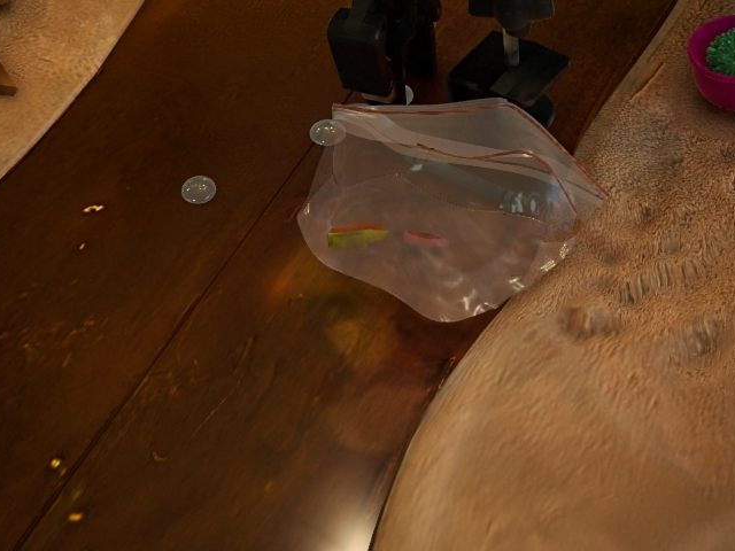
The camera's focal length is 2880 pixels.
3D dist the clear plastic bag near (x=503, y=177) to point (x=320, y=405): 0.5 ft
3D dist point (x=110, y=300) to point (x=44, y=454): 0.4 ft
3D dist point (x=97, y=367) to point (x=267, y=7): 1.0 ft
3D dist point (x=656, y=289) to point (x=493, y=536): 0.7 ft
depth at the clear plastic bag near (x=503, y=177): 5.0 ft
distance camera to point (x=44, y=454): 4.8 ft
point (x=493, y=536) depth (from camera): 4.6 ft
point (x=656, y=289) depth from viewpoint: 5.0 ft
